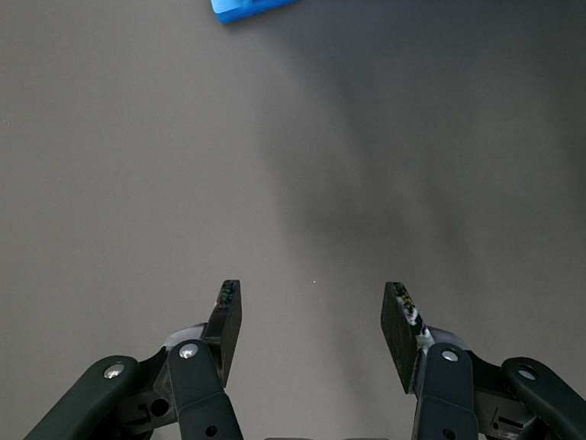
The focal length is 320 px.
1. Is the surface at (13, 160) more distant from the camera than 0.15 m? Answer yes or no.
yes
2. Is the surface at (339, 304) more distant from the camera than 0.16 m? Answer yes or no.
yes
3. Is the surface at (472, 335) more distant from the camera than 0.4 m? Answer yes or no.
no
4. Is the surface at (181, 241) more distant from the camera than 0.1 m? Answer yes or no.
yes
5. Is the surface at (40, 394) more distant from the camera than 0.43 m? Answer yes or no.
no
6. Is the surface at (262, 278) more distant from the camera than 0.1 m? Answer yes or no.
yes
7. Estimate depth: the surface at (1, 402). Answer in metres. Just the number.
0.273
